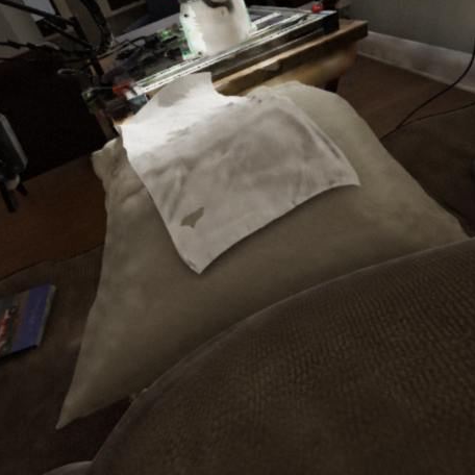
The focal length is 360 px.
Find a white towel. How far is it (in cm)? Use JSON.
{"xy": [276, 167], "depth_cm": 37.4}
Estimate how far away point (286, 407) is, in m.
0.16
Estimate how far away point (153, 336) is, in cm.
33.8
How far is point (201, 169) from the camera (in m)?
0.38
